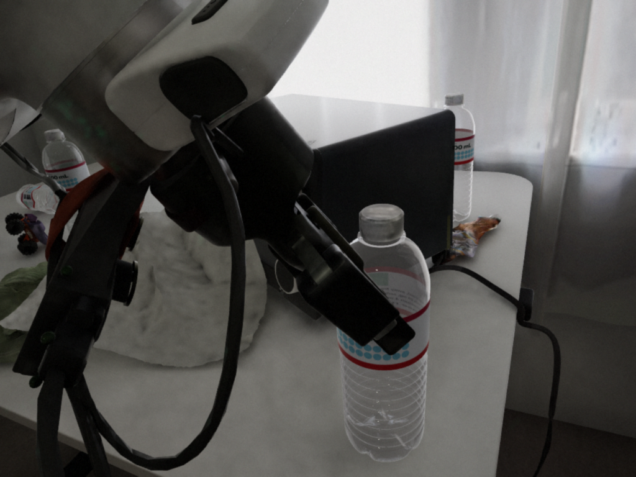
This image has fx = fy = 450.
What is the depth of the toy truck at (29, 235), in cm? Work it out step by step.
Physical size ≈ 7.2 cm
Edges: (16, 213), (37, 248)
Size in pixels = sqrt((37 - 16)^2 + (248 - 213)^2) = 41 px
Depth = focal length * physical size / size in pixels = 450 * 7.2 / 41 = 79.0 cm
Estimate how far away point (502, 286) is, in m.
0.56
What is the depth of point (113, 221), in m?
0.20
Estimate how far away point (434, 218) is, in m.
0.56
